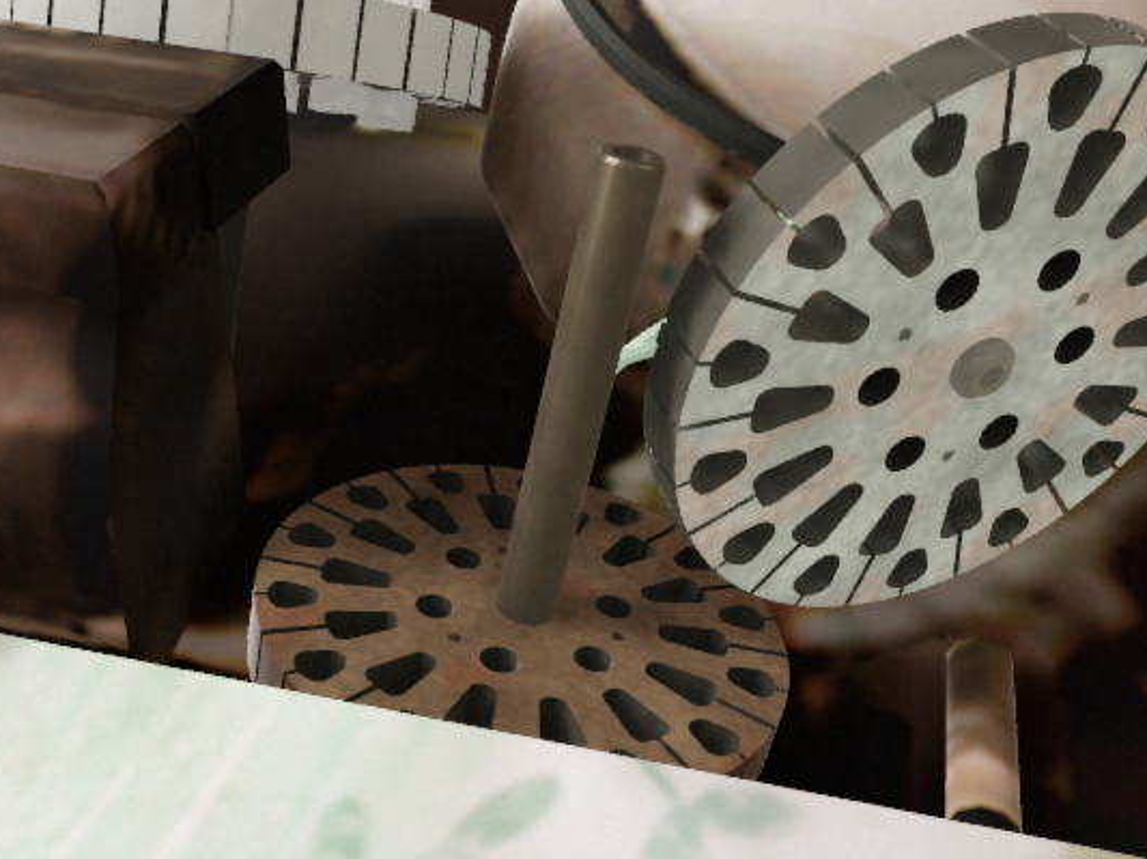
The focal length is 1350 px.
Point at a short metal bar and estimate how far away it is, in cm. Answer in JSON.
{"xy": [982, 789], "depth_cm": 25.7}
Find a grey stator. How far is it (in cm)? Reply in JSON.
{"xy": [1068, 347], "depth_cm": 27.8}
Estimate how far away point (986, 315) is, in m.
0.257
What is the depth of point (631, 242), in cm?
22.9
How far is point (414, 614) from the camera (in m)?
0.263
